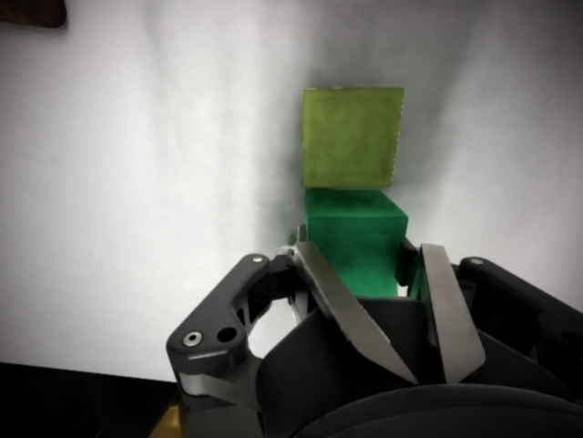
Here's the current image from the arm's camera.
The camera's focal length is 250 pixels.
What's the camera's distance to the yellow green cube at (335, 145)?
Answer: about 14.4 centimetres
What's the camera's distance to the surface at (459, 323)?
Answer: about 7.1 centimetres
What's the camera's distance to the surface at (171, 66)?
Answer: about 18.2 centimetres
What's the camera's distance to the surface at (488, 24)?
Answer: about 16.3 centimetres
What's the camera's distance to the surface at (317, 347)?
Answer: about 7.5 centimetres
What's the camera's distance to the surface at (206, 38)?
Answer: about 17.4 centimetres
